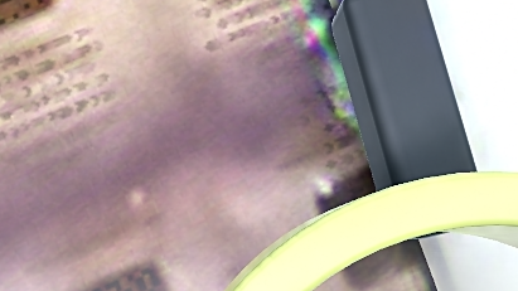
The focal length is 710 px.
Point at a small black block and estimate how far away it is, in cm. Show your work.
Position in the image: (383, 39)
Endpoints: (351, 98), (448, 71)
Size in the image = sqrt((448 - 351)**2 + (98 - 71)**2) = 101 px
Real size ~ 2.3 cm
Distance from the camera = focal length * real size / size in the image = 710 * 2.3 / 101 = 16.2 cm
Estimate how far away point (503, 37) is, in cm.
17.8
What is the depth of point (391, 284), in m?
0.172
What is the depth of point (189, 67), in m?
0.178
